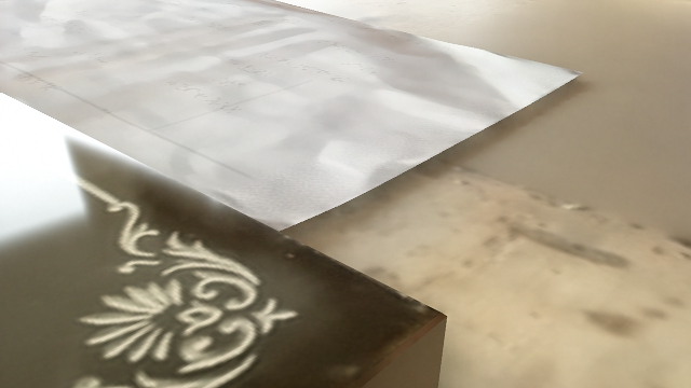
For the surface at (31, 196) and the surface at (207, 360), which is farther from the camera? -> the surface at (31, 196)
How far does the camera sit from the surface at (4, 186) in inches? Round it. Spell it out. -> six inches
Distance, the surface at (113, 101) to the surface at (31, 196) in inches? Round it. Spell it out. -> four inches
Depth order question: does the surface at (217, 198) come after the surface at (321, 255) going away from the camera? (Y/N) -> Y
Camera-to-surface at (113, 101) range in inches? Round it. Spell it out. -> ten inches
